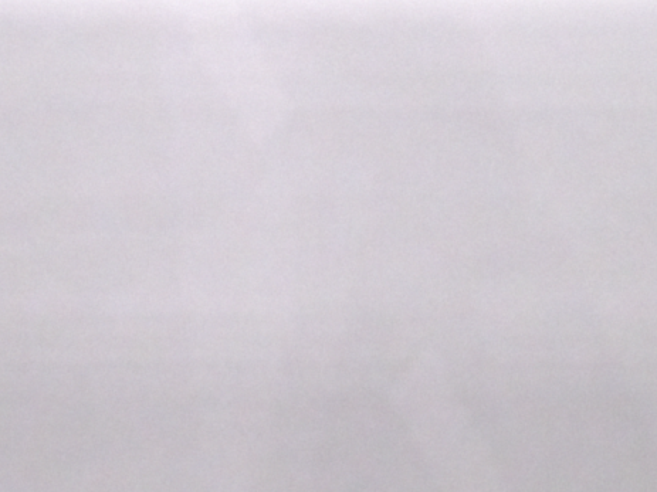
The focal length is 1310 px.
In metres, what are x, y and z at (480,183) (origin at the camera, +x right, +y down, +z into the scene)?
(0.004, -0.001, 0.032)

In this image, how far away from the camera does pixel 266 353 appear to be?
0.099 feet

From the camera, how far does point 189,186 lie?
0.031m

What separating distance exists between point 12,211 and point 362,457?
10 millimetres

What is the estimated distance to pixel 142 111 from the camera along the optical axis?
0.032m

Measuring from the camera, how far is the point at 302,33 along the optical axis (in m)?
0.032

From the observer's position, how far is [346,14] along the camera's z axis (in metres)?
0.033

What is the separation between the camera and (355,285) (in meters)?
0.031

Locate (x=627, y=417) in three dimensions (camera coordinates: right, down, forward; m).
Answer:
(0.007, 0.004, 0.030)

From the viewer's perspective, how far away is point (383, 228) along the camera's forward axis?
0.031m

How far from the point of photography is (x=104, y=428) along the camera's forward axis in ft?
0.097

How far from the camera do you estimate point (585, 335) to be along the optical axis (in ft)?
0.101

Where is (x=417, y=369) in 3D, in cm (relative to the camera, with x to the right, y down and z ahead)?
(0.2, 0.3, 3.0)
